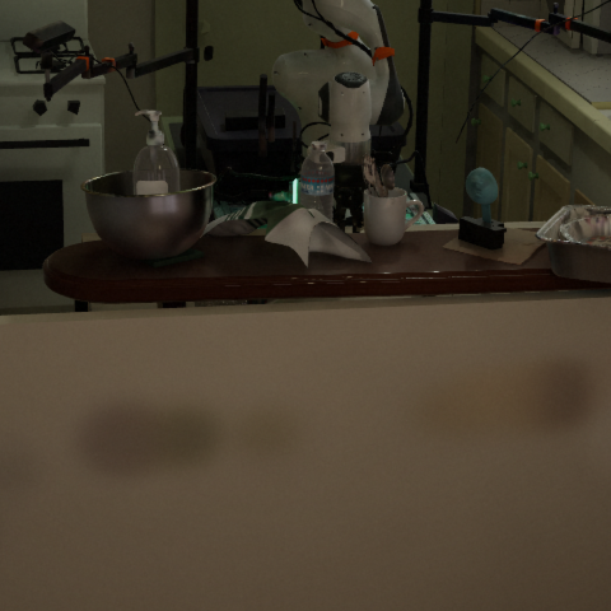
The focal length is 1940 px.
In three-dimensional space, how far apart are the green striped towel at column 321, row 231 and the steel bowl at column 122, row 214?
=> 0.4 m.
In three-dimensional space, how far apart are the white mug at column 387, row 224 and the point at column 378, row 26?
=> 0.6 m.
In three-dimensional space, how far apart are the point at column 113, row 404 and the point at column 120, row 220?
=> 0.3 m.
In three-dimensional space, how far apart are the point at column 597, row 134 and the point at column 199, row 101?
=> 1.2 m.
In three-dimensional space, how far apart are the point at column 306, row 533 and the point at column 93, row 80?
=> 2.4 m.
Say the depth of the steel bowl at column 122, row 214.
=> 3.6 m.
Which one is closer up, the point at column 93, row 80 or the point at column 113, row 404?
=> The point at column 113, row 404.
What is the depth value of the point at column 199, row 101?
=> 5.0 m.
